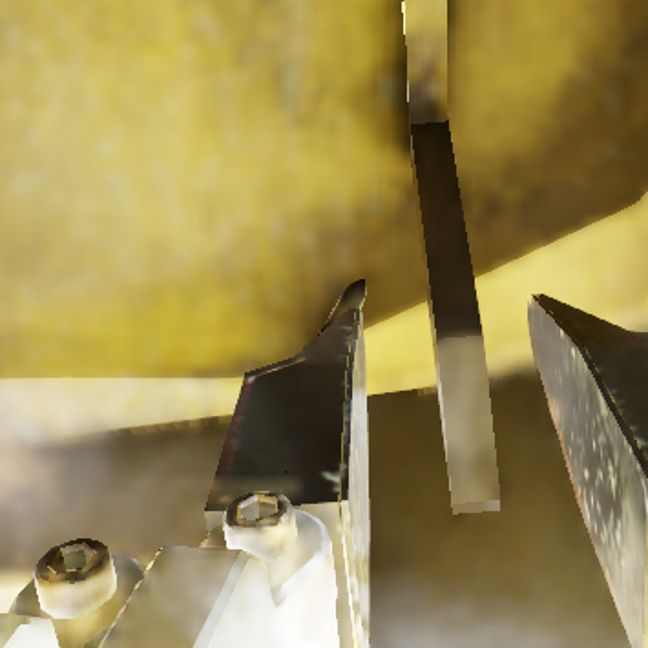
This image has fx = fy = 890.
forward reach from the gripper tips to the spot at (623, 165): 4.1 cm.
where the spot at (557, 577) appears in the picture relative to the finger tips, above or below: Below.
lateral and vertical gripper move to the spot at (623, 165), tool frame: Right: 3.6 cm, up: 1.4 cm.
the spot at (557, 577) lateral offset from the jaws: Right: 2.2 cm.
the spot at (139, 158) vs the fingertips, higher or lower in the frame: Higher.
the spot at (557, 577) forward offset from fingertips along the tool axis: 0.6 cm.
